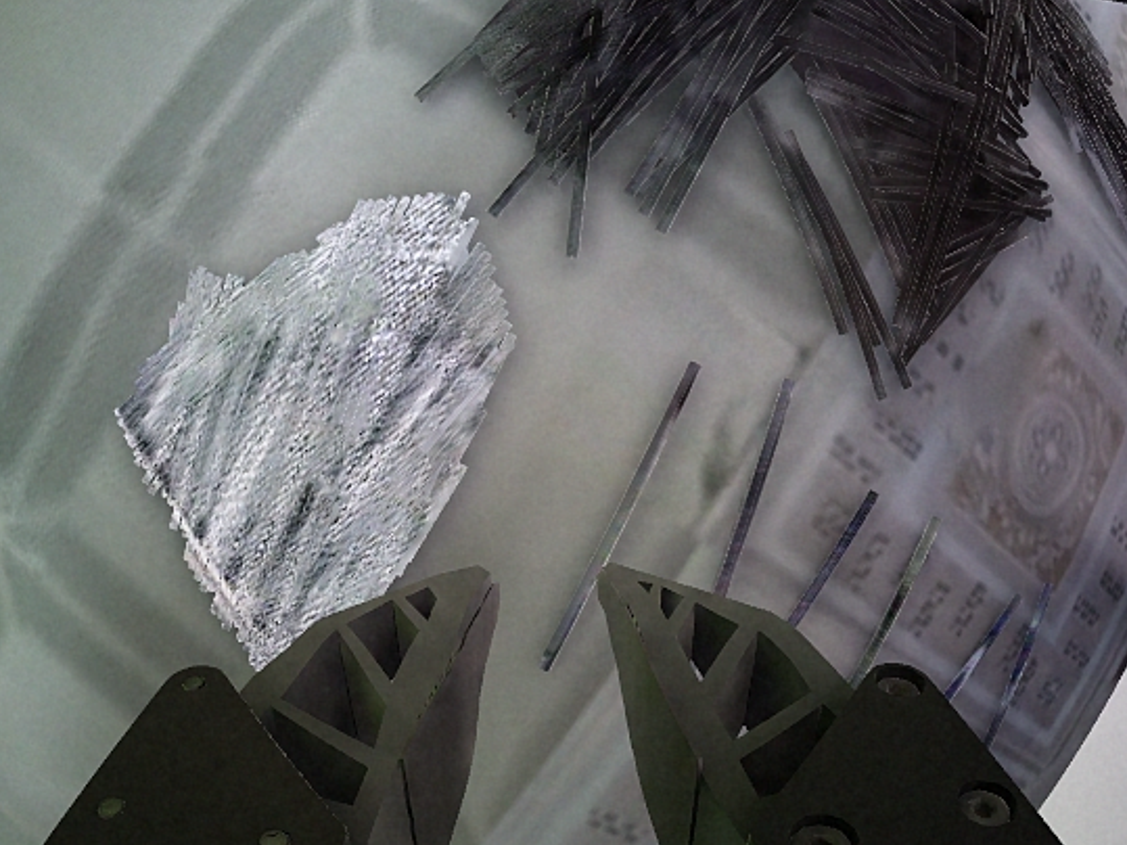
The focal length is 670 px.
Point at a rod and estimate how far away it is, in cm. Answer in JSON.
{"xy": [622, 511], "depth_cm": 21.9}
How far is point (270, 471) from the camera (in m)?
0.20
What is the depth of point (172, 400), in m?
0.20
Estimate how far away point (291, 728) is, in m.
0.06
